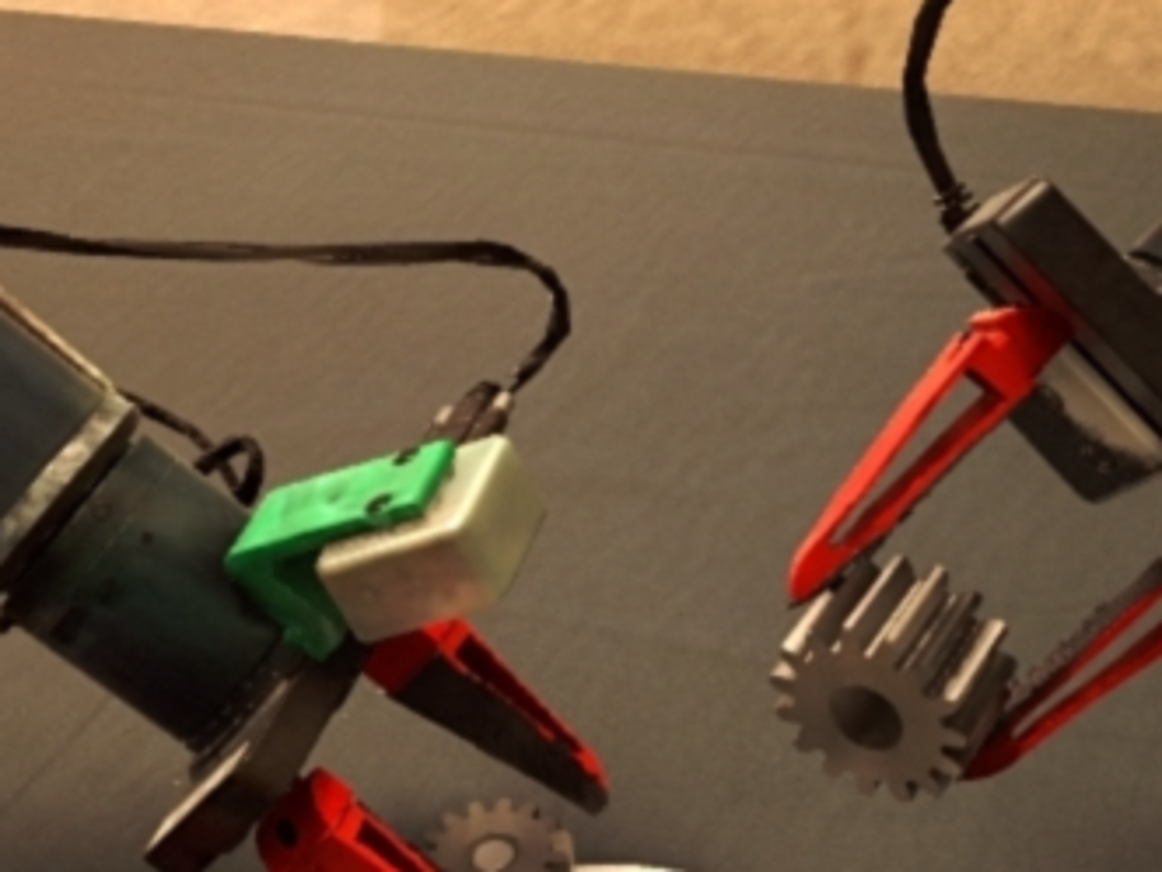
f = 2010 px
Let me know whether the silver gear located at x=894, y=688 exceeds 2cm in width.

Yes

